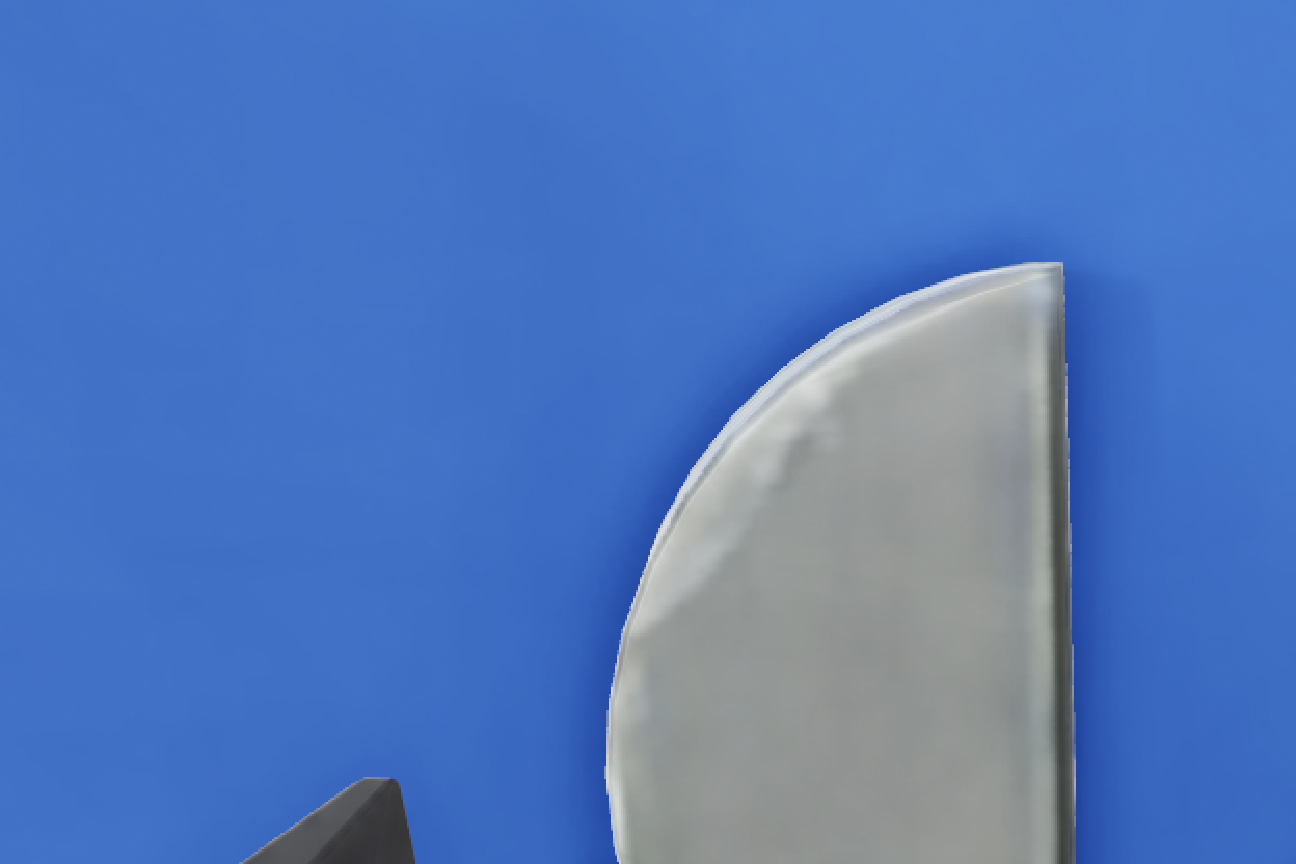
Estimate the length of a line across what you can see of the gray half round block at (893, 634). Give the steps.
Real size ≈ 4.6 cm
Opposite edges: (621, 634), (1071, 634)
Size in pixels = 1071 − 621 = 450 px
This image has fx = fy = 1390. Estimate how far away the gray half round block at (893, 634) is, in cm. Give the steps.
Distance = focal length × real size ÷ size in pixels = 1390 × 4.6 ÷ 450 = 14.2 cm
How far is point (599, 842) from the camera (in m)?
0.165
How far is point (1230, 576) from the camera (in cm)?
16.5
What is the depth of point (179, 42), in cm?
15.7
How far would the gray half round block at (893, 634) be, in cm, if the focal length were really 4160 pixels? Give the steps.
Distance = focal length × real size ÷ size in pixels = 4160 × 4.6 ÷ 450 = 42.5 cm
